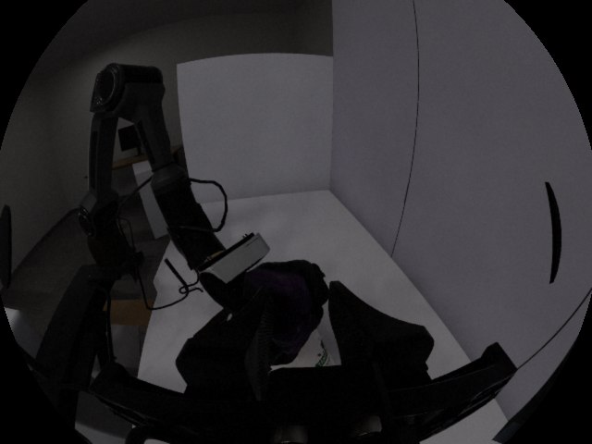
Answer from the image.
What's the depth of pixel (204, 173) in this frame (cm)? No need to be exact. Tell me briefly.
The depth of pixel (204, 173) is 72 cm.
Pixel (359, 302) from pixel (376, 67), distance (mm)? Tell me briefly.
Going straight from pixel (359, 302) to pixel (376, 67) covers 556 mm.
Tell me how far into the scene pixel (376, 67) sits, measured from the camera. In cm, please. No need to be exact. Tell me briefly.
The distance between the lens and pixel (376, 67) is 40 cm.
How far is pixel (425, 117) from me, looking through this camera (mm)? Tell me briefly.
Along the camera's viewing axis, pixel (425, 117) is 311 mm out.
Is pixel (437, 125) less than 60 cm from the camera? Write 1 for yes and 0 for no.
1
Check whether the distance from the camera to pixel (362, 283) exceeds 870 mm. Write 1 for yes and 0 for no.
0
